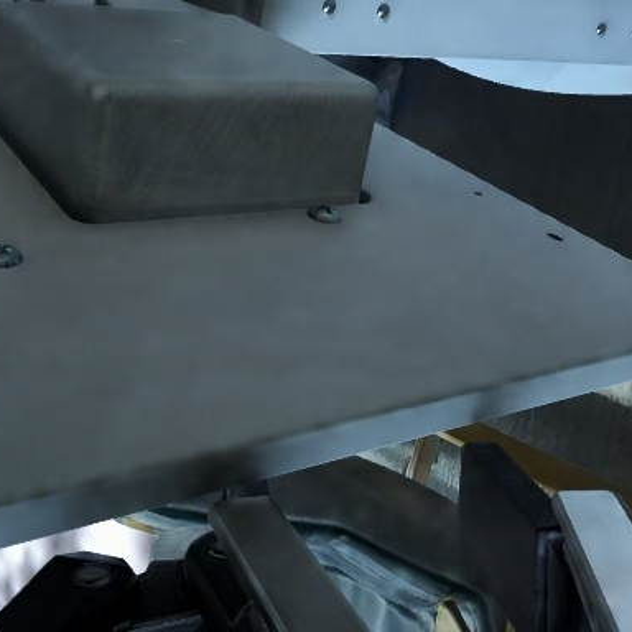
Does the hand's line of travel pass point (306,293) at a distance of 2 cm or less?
no
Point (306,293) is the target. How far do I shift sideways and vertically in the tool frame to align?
0.3 in left; 1.2 in up.
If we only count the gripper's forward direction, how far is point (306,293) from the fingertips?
Approximately 0.9 in.
